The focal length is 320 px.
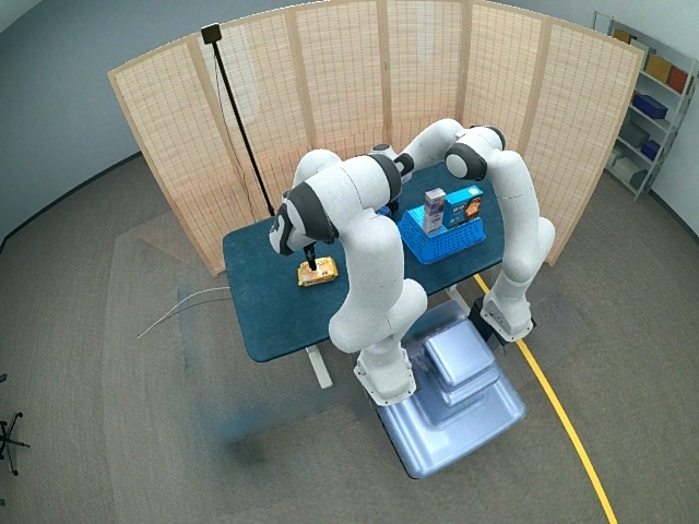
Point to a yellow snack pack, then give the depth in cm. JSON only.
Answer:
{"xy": [306, 280], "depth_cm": 120.3}

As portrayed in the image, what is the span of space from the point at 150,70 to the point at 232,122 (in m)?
0.58

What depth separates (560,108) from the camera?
131.6cm

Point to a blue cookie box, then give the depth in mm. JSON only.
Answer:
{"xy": [464, 200], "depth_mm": 1124}

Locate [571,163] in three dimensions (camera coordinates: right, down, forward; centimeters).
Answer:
(132.9, -59.1, 149.4)

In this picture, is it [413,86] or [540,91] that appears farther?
[413,86]

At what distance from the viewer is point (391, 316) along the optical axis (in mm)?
702

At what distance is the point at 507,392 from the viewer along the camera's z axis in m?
1.21

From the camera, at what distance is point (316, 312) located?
1160 millimetres

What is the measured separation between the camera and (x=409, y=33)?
1.45m

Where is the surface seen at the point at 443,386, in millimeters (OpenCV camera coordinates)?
(319, 422, 975)

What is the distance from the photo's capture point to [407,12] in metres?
1.35

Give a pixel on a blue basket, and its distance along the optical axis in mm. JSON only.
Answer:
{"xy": [412, 218], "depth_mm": 1276}

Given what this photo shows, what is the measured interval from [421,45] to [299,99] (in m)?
0.80

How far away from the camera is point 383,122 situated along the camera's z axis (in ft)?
6.29

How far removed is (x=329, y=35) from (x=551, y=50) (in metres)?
1.19

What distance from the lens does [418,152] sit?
895mm

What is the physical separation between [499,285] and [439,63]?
145.2cm

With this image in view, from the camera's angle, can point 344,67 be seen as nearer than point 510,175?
No

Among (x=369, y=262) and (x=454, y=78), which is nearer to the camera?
(x=369, y=262)
